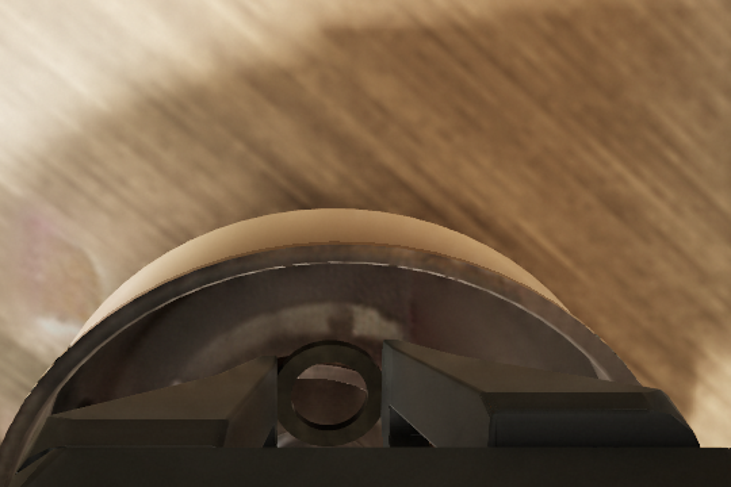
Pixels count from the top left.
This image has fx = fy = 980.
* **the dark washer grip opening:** 0.02 metres
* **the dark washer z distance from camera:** 0.17 metres
